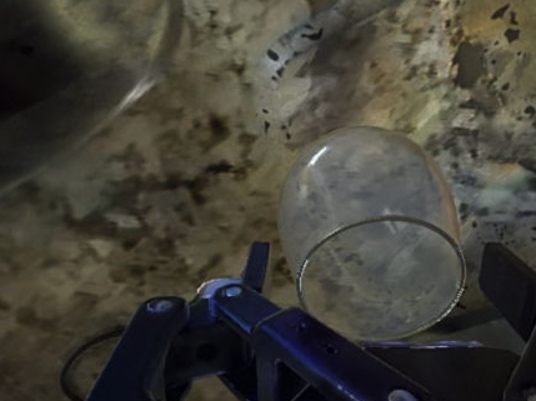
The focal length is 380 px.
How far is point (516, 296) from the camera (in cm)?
12.9
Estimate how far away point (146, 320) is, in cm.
9.5
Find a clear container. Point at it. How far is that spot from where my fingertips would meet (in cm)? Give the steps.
Where the fingertips would meet: at (371, 249), depth ≈ 16.8 cm
Clear container: at (347, 234), depth ≈ 23.2 cm
Ahead = object depth - fingertip depth = 23.2 - 16.8 = 6.4 cm
Right of the fingertips ≈ -0.3 cm
Down from the fingertips ≈ 0.3 cm
Distance = √(ahead² + right² + down²) = √(6.4² + (-0.3)² + 0.3²) = 6.4 cm
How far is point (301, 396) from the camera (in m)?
0.076
